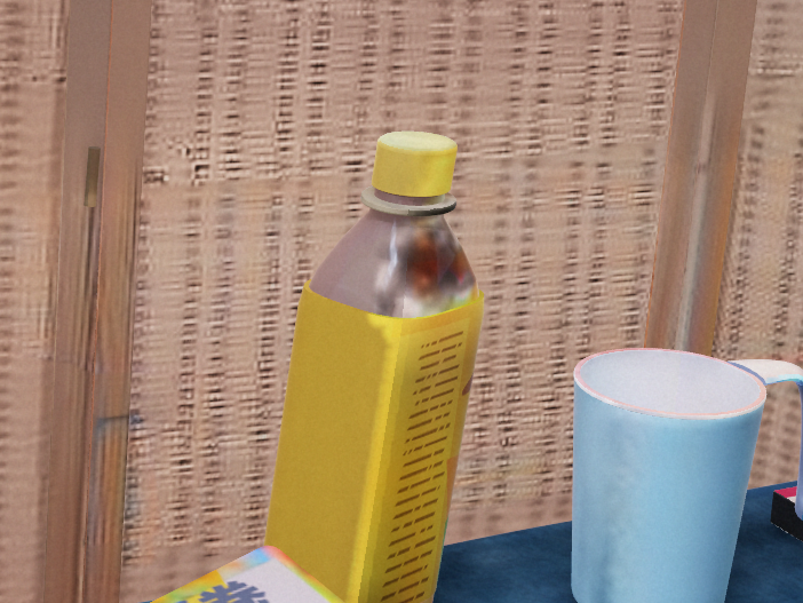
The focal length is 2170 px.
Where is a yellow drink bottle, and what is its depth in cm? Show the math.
Position in the image: (406, 319)
Endpoints: (286, 394), (464, 425)
Span in pixels = sqrt((464 - 286)**2 + (425 - 394)**2) = 181 px
Real span ~ 7.0 cm
Distance = focal length * real span / span in pixels = 2170 * 7.0 / 181 = 83.9 cm
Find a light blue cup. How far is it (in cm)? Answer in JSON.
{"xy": [660, 460], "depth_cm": 85.2}
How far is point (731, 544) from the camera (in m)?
0.883
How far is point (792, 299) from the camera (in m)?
1.672
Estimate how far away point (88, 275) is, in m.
1.450
